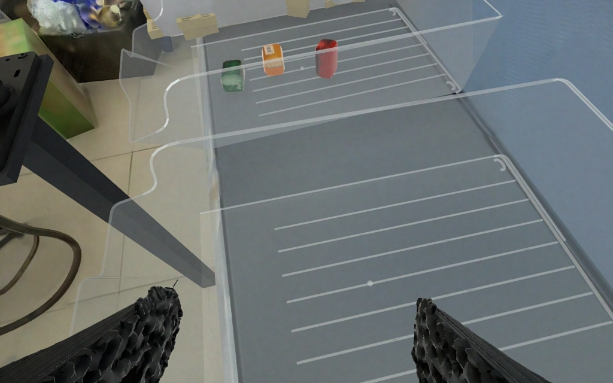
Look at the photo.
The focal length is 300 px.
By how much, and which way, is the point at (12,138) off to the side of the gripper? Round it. Left: 13 inches.
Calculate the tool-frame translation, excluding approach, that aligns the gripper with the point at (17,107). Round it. Left: 13 inches, then up: 1 inch.
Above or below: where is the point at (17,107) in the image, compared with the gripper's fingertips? In the image, the point at (17,107) is above the gripper's fingertips.
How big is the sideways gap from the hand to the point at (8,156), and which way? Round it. Left: 13 inches.
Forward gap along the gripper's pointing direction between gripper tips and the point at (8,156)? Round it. 9 inches.
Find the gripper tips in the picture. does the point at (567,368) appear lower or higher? The point at (567,368) is lower in the picture.
